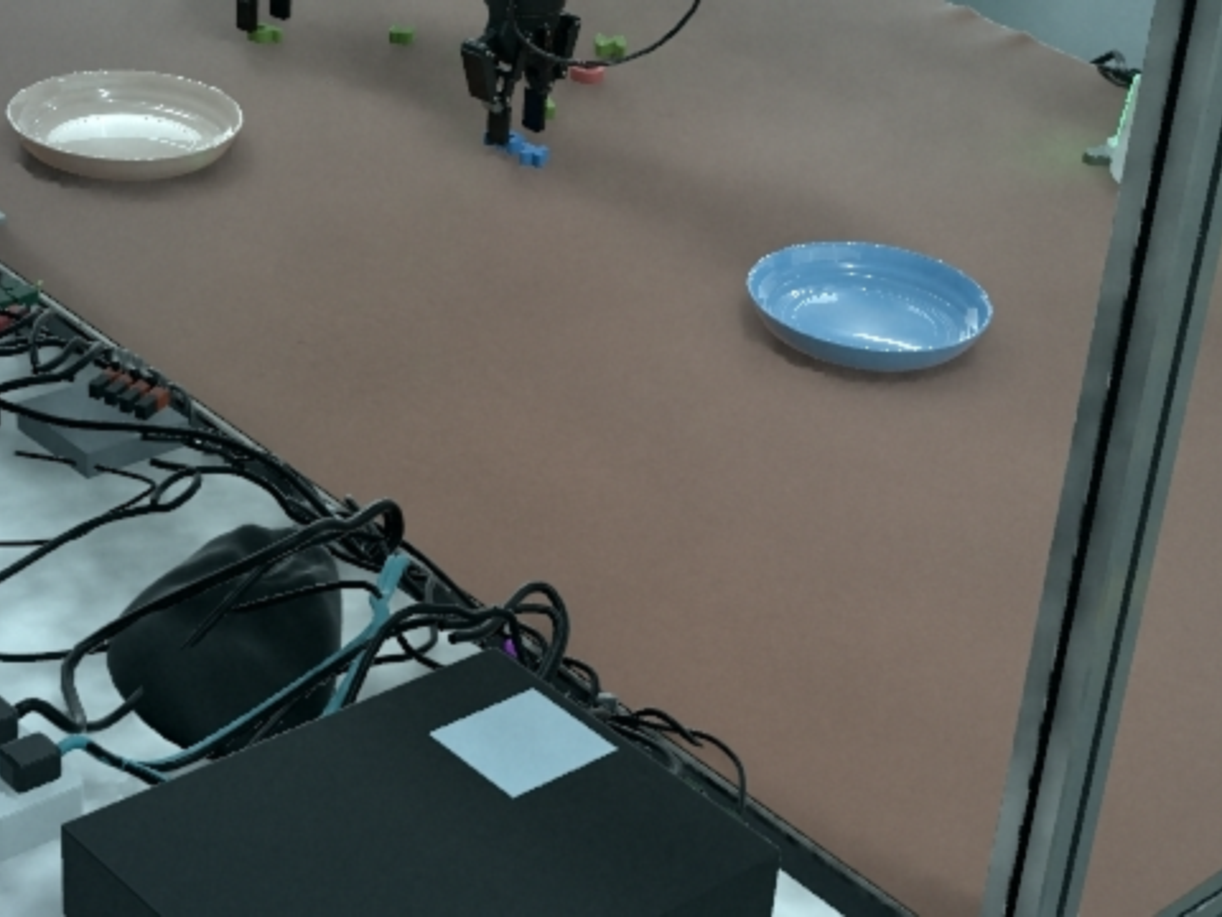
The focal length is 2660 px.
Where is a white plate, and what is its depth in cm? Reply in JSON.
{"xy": [138, 105], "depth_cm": 239.4}
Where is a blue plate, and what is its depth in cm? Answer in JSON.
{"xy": [831, 309], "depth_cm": 218.3}
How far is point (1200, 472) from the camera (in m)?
2.021
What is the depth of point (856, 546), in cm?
186.9
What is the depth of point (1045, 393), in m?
2.108
